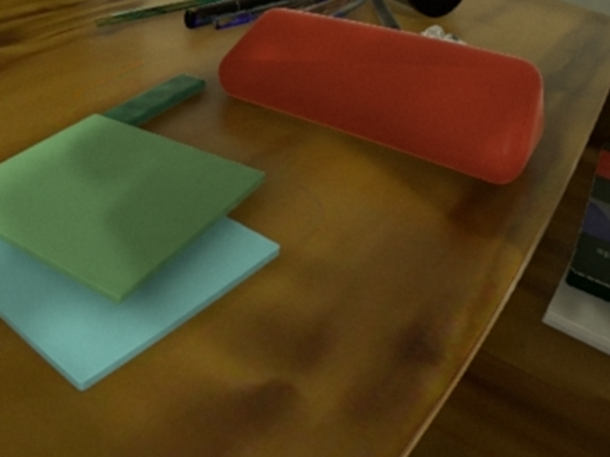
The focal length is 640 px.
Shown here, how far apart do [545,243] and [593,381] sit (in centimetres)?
14.0

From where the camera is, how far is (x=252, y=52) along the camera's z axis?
33.0 centimetres

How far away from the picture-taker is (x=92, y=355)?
18.0 cm

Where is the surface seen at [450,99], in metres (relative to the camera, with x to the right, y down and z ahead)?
(0.069, -0.058, 0.294)

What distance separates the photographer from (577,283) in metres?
0.41

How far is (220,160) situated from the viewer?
27.3cm

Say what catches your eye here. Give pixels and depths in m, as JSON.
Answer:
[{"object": "red glasses case", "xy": [481, 133], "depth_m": 0.288}, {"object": "dark green bar", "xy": [139, 112], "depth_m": 0.308}]

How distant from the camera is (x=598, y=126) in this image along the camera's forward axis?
2.020ft

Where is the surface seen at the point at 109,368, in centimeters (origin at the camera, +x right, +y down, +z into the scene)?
(-5.6, 4.2, 17.9)

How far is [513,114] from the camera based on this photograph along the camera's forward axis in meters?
0.28

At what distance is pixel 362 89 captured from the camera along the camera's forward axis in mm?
308

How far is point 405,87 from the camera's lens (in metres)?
0.30

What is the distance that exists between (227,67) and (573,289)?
27.1cm
